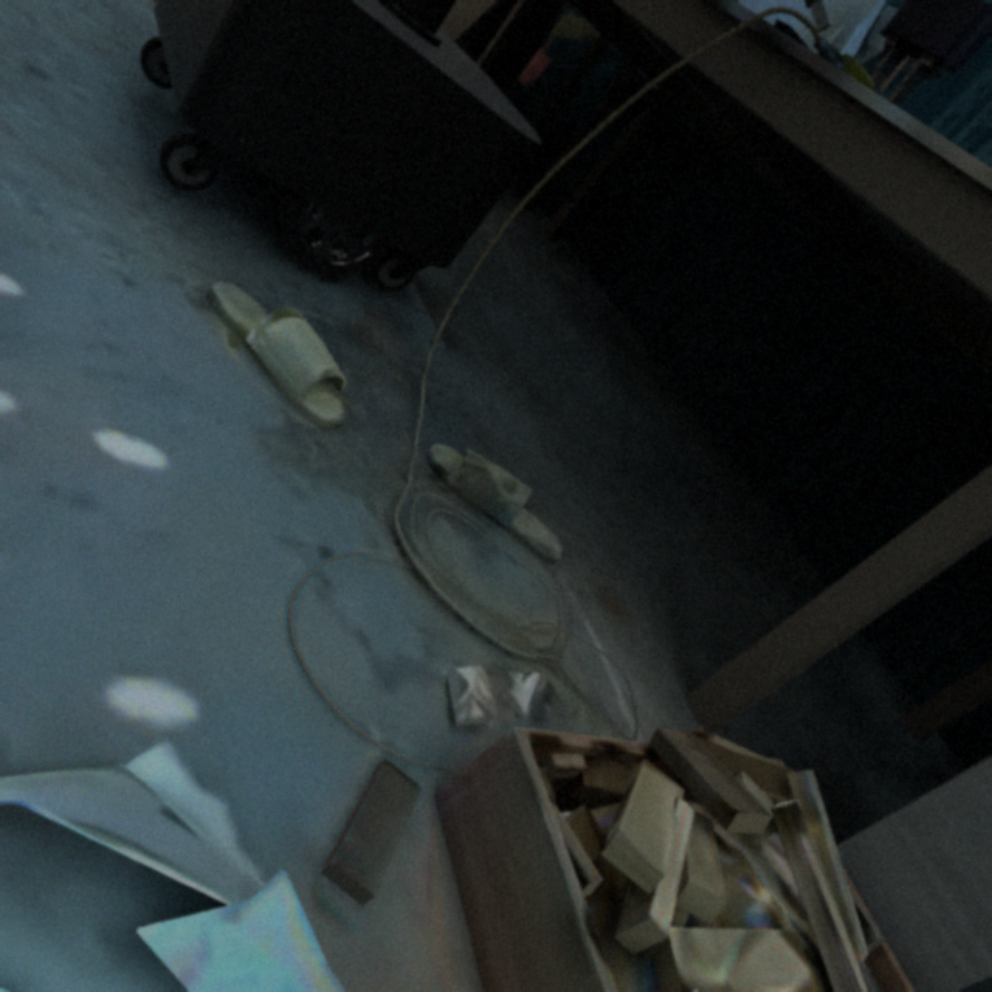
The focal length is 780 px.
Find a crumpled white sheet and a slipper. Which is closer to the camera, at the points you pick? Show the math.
Crumpled white sheet: at (110, 805), depth: about 51.9 cm
Slipper: at (292, 349), depth: about 106.5 cm
Compare the depths: 51.9 < 106.5
Closer to the camera: crumpled white sheet
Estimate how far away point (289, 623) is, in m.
0.783
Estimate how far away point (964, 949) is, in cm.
82.9
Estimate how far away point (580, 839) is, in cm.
68.0
